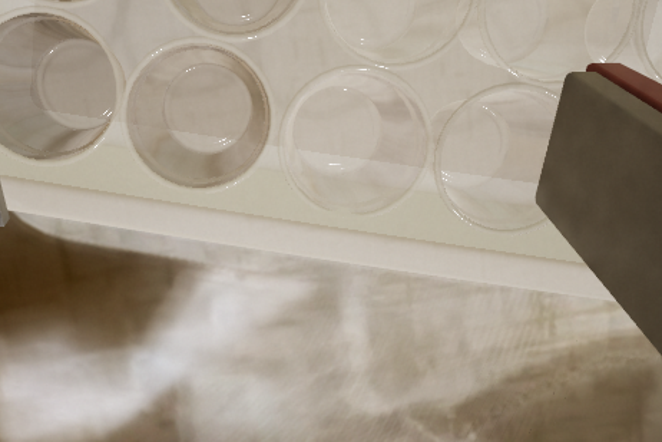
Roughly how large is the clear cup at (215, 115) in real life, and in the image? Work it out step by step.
Real size ≈ 4.4 cm
Opposite edges: (120, 101), (276, 125)
Apparent size = √((276 − 120)² + (125 − 101)²) = 158 px
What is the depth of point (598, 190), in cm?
6.4
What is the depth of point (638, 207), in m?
0.058
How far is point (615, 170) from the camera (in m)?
0.061
